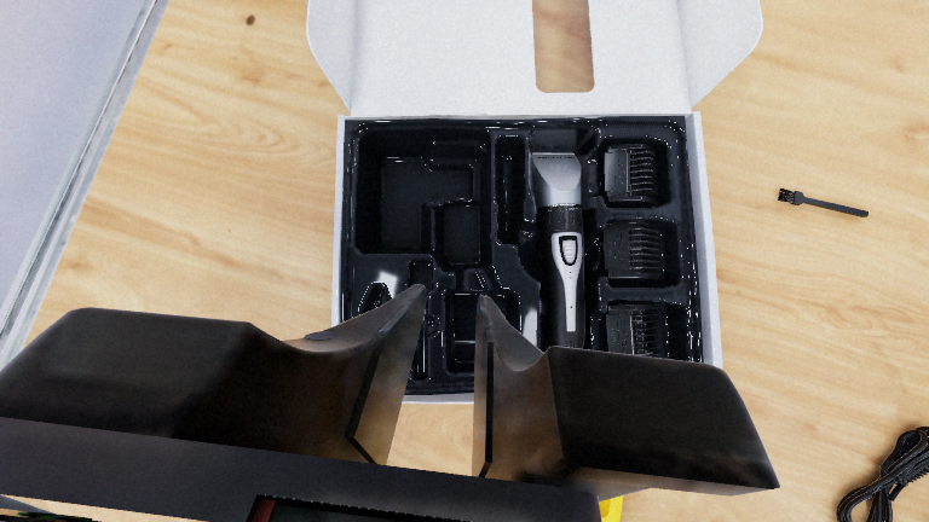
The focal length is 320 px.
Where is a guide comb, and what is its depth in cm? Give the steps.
Position in the image: (641, 162)
Opposite edges: (630, 144), (630, 205)
Size in the image = 205 - 144 = 61 px
Physical size ≈ 4.9 cm
Depth = focal length × physical size / size in the image = 320 × 4.9 / 61 = 25.7 cm
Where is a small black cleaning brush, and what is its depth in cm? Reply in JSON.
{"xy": [797, 198], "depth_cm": 29.0}
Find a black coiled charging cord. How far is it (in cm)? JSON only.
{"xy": [909, 454], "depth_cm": 26.0}
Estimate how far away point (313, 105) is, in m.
0.31
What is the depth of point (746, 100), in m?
0.30
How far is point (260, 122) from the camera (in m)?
0.30
